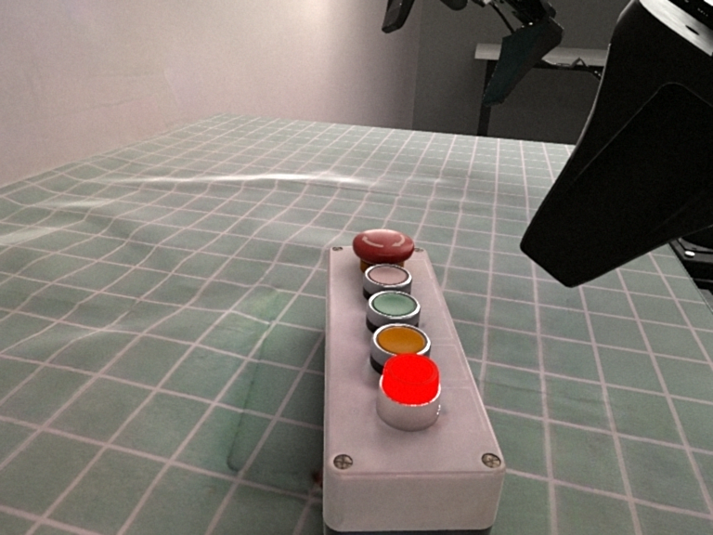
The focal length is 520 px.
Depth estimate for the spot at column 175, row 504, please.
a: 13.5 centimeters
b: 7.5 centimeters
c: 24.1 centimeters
c
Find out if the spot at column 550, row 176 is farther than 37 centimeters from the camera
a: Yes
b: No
a
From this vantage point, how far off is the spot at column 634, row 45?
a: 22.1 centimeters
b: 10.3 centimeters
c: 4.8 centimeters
b
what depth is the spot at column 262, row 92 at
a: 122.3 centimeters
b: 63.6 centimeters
a
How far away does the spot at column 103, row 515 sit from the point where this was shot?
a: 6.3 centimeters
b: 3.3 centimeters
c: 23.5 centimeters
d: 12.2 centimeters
c
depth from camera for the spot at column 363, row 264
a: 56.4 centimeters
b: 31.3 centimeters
b
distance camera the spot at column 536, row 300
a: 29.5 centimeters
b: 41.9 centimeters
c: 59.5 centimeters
b
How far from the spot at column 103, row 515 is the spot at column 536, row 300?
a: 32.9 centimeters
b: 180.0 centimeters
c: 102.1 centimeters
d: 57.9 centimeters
a
